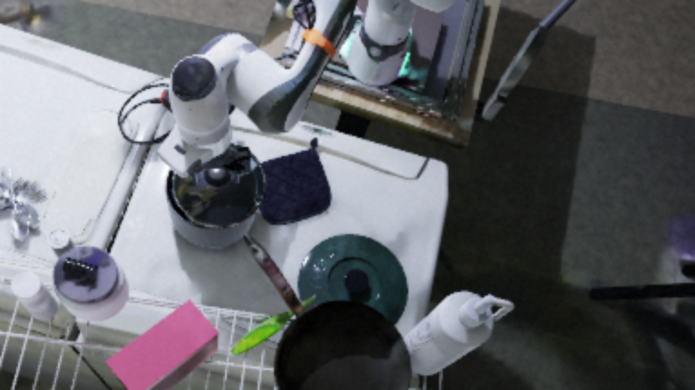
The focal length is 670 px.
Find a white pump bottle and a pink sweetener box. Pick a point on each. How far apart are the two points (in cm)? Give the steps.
White pump bottle: at (438, 338), depth ≈ 93.3 cm
Pink sweetener box: at (173, 336), depth ≈ 92.2 cm
Difference across the image ≈ 36.5 cm
Depth difference = 93.3 - 92.2 = 1.1 cm
Distance = √(difference across the image² + depth difference²) = √(36.5² + 1.1²) = 36.5 cm
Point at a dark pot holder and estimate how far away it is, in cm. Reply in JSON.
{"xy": [289, 198], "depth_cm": 148.8}
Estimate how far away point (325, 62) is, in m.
1.066
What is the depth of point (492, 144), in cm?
276.1
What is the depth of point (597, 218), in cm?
271.9
